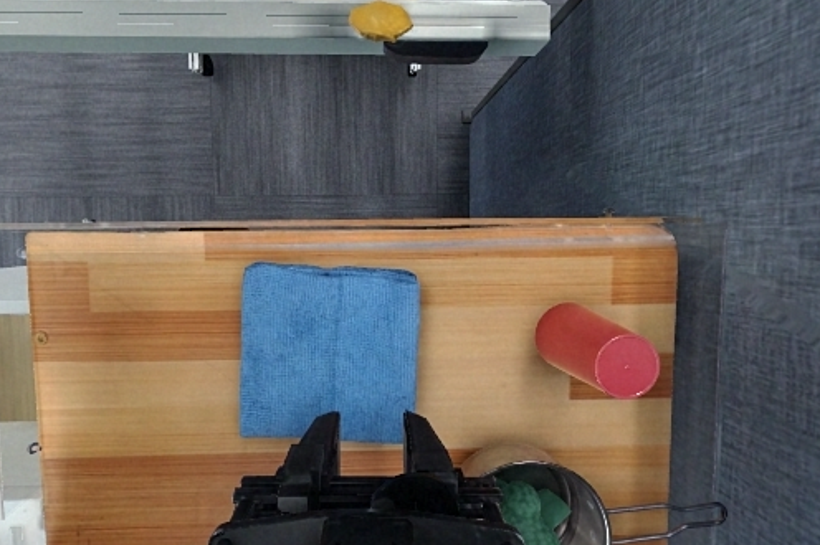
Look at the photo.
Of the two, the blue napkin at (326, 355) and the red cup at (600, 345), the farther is the blue napkin.
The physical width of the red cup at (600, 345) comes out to 1.4 inches.
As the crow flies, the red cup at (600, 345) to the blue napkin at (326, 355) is 5.7 inches.
